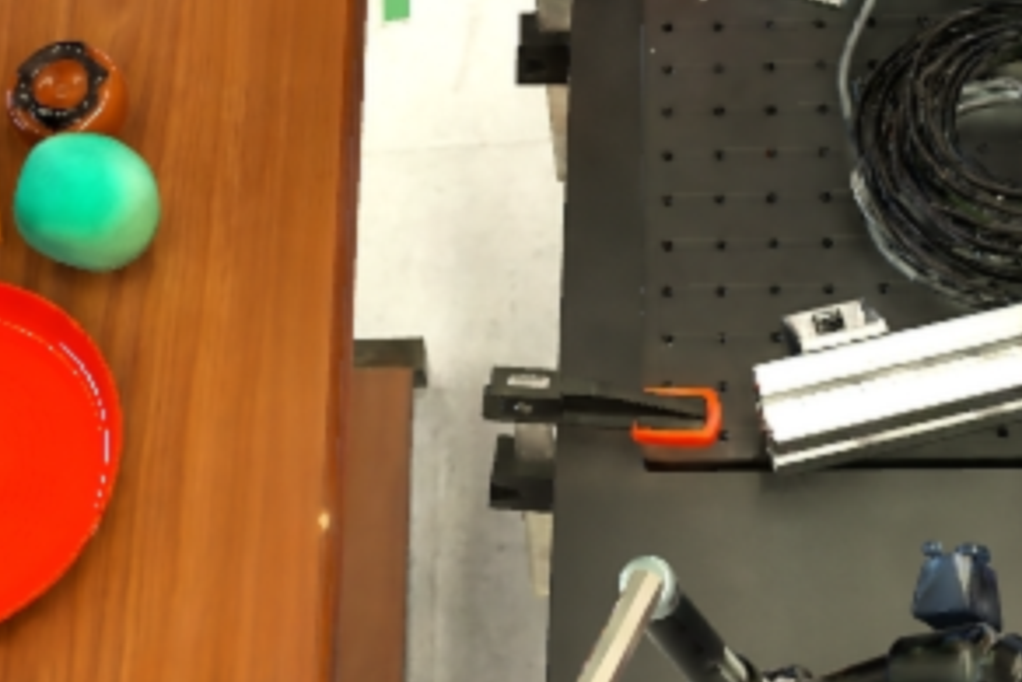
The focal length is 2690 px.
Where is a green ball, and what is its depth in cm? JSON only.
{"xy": [113, 222], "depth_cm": 123.6}
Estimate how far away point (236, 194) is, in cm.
129.1
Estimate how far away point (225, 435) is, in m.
1.228
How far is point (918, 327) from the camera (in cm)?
125.4
